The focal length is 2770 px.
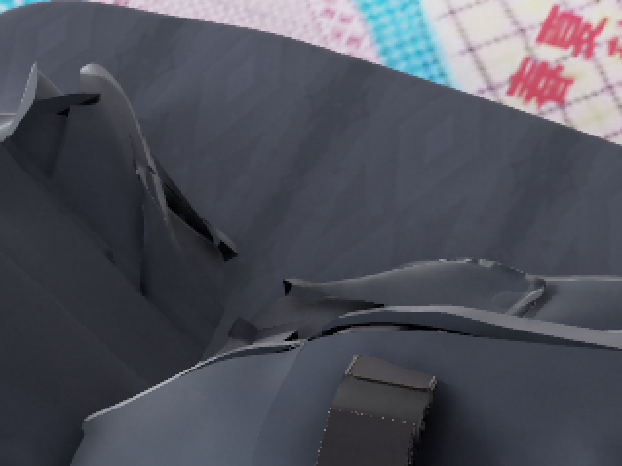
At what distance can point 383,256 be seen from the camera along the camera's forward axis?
1.097m

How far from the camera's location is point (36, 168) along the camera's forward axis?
1027mm

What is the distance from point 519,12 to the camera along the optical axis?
1.342m

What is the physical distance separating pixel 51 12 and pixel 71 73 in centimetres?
3.7

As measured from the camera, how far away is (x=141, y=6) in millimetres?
1353

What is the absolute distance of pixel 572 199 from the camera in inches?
44.08

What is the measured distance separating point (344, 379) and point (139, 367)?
179 millimetres

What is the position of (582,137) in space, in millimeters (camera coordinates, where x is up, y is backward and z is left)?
(39, -1143, -111)

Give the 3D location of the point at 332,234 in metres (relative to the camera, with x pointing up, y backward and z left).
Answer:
(-0.001, -1.105, -0.009)

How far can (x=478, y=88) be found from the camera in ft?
4.312

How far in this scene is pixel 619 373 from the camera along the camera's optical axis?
0.809 m

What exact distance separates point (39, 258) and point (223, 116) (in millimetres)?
195

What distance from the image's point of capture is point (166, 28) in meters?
1.200

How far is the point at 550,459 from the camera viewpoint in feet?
2.580

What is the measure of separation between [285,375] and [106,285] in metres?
0.174

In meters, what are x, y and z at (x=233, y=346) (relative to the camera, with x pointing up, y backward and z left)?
(-0.042, -1.027, 0.029)
